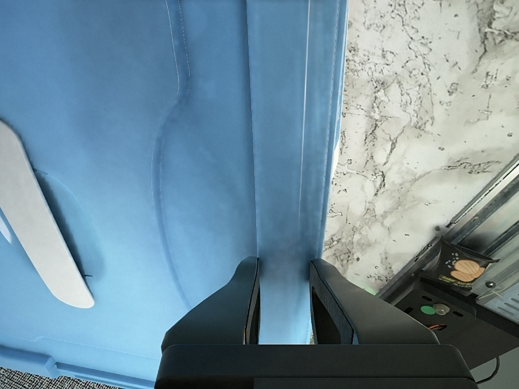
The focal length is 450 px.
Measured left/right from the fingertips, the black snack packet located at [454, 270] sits 6.9 inches to the right.
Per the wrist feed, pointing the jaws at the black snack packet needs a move down.
